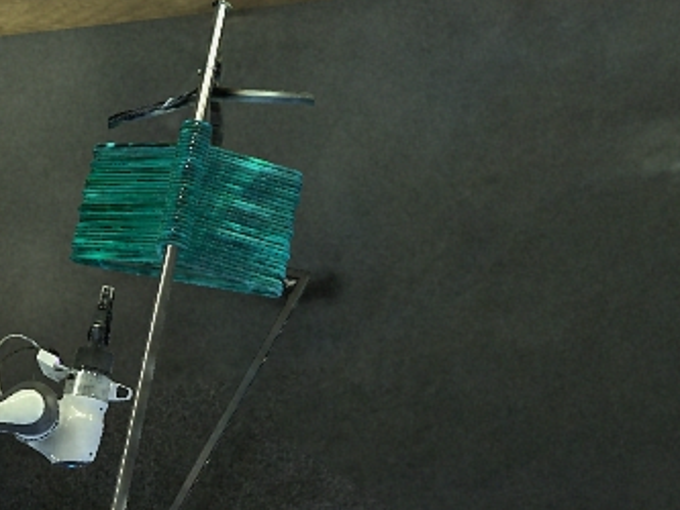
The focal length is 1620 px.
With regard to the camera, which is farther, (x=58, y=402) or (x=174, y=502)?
(x=174, y=502)

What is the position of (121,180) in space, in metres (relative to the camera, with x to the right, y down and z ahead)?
(-0.427, -0.146, 3.154)

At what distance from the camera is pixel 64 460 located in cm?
301.1

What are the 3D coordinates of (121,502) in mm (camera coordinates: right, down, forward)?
(-381, 432, 2806)

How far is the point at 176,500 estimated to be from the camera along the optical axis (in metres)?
4.256

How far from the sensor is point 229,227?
311.7cm

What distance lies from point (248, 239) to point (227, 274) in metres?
0.083

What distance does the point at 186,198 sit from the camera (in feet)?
9.789

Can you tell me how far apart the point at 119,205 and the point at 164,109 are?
21.8 centimetres

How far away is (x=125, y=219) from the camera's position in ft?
10.245

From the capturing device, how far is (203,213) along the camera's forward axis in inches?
122.30

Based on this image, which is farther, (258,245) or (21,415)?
(258,245)

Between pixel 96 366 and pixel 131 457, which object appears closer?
pixel 131 457

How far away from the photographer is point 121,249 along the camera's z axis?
3.101 m

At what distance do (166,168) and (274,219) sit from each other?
23.3cm

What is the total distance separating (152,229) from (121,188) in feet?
0.345

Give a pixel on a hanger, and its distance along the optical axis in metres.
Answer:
[276, 96], 3.222 metres

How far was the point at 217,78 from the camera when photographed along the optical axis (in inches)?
128.26
